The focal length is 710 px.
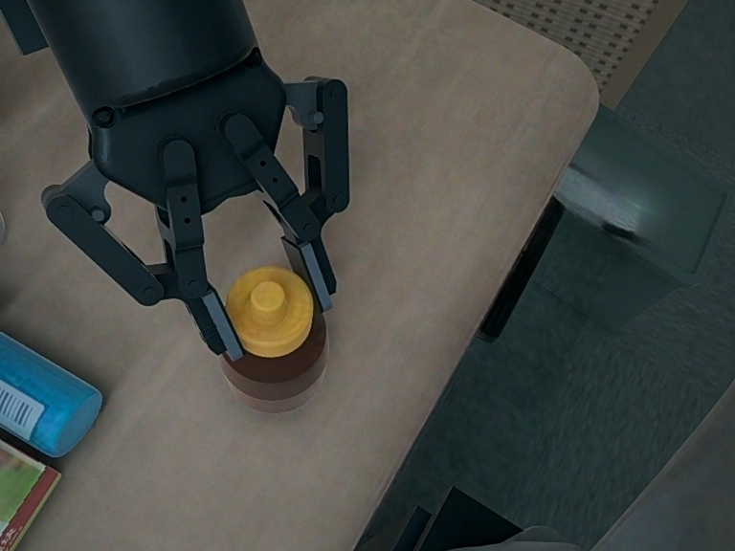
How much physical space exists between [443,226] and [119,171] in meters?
0.268

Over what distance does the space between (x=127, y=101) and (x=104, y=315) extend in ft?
0.729

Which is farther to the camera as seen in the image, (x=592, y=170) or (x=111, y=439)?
(x=592, y=170)

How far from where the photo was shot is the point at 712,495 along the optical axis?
11.3 centimetres

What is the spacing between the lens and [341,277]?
475mm

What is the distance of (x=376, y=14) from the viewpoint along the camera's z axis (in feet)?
1.889

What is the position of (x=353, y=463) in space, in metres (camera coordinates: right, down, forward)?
(-0.008, 0.112, 0.425)

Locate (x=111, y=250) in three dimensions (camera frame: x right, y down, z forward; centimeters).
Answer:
(-10.2, -1.0, 28.5)

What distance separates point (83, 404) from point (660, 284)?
2.985ft

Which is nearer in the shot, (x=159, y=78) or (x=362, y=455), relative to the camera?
(x=159, y=78)

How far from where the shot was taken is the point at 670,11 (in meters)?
0.983

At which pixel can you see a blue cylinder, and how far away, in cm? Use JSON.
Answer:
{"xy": [32, 393], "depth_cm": 37.6}

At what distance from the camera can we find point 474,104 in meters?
0.549

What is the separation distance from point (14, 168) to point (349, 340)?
0.254 meters

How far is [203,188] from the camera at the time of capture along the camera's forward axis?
0.296 meters

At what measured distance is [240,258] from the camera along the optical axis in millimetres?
472

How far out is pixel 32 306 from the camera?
1.452 feet

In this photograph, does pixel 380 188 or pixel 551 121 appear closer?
pixel 380 188
